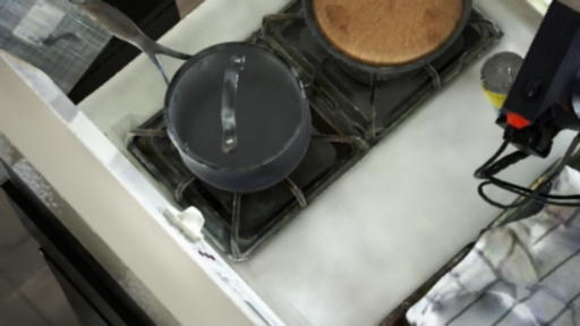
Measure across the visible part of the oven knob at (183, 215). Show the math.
Physical size ≈ 4.5 cm
Opposite edges: (168, 204), (201, 228)
Apparent size = √((201 - 168)² + (228 - 204)²) = 41 px
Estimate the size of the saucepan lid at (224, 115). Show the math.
Physical size ≈ 16.5 cm
Opposite edges: (184, 156), (283, 57)
Apparent size = √((283 - 184)² + (156 - 57)²) = 140 px
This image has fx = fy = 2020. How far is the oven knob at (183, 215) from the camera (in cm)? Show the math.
Depth = focal length × physical size / apparent size = 2020 × 4.5 / 41 = 221.7 cm
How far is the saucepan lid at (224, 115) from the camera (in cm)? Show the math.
Depth = focal length × physical size / apparent size = 2020 × 16.5 / 140 = 238.1 cm
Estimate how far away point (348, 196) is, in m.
2.42
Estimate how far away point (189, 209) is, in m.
2.18
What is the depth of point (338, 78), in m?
2.51
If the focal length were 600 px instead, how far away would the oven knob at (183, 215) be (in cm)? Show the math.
Depth = focal length × physical size / apparent size = 600 × 4.5 / 41 = 65.9 cm
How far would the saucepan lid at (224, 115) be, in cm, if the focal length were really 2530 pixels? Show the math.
Depth = focal length × physical size / apparent size = 2530 × 16.5 / 140 = 298.2 cm
